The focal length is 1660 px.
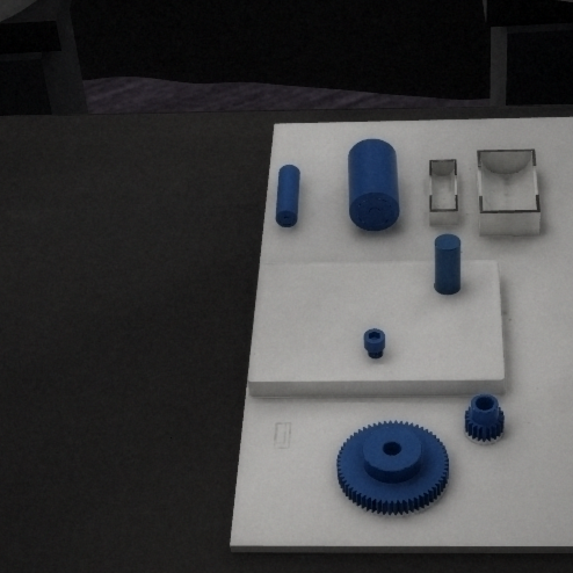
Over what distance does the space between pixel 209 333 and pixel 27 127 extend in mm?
271

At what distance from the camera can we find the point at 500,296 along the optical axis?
40.16 inches

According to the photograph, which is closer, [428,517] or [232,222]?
[428,517]

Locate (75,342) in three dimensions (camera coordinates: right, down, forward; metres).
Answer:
(-0.132, 0.035, 1.044)

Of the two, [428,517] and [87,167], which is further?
[87,167]

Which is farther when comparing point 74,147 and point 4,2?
point 4,2

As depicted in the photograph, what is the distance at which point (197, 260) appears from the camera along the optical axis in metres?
1.094

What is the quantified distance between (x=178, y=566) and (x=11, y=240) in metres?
0.312

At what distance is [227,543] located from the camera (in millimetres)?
916

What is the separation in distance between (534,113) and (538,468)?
342 millimetres

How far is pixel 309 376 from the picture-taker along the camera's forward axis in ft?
3.212

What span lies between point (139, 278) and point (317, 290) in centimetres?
12.6

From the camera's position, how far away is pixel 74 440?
0.982 meters

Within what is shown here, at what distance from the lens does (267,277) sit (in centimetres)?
104.7

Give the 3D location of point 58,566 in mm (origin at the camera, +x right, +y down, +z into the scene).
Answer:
(-125, 154, 912)

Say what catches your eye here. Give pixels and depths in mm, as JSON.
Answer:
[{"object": "small blue gear", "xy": [488, 426], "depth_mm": 944}, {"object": "blue peg", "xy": [448, 258], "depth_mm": 1003}, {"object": "large blue cylinder", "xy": [379, 212], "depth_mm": 1084}, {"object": "thin blue cylinder", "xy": [288, 214], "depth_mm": 1096}, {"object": "large blue gear", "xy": [377, 461], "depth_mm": 917}]

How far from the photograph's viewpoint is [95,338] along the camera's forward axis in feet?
3.431

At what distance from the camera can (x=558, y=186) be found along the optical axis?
1.115 m
